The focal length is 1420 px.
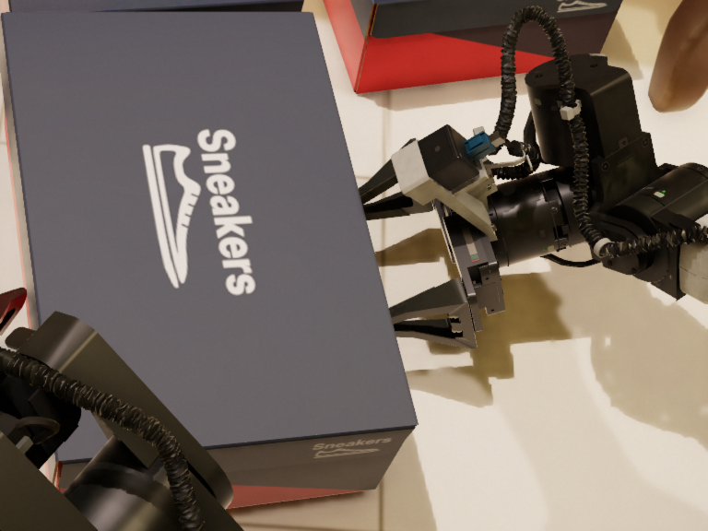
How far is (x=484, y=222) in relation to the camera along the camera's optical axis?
0.951m

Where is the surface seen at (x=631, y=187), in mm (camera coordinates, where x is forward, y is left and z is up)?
(957, -187, 52)

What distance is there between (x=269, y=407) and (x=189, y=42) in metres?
0.278

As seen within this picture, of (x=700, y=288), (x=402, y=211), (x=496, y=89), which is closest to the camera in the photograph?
(x=700, y=288)

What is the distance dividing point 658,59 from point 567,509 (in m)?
0.400

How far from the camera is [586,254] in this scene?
1109 mm

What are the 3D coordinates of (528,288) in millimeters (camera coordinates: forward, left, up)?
(1084, -133, -17)

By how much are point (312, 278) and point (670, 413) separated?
12.17 inches

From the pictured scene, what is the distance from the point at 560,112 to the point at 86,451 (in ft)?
1.211

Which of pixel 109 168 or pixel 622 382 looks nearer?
pixel 109 168

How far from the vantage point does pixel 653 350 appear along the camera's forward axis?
3.509ft

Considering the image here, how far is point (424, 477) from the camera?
987mm

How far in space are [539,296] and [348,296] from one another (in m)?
0.228

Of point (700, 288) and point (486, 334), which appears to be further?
point (486, 334)

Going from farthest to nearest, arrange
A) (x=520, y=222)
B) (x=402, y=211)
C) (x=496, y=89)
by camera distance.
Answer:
(x=496, y=89) > (x=402, y=211) > (x=520, y=222)

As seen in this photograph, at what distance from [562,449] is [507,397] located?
5.4 centimetres

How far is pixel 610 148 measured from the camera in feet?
3.075

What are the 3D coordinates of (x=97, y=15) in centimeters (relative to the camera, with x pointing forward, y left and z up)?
(97.1, 17.6, 17.1)

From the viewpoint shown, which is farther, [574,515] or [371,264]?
[574,515]

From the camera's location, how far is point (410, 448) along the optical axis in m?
0.997

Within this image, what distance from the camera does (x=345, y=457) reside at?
88.8cm

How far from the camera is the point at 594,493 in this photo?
998mm

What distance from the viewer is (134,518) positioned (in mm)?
617
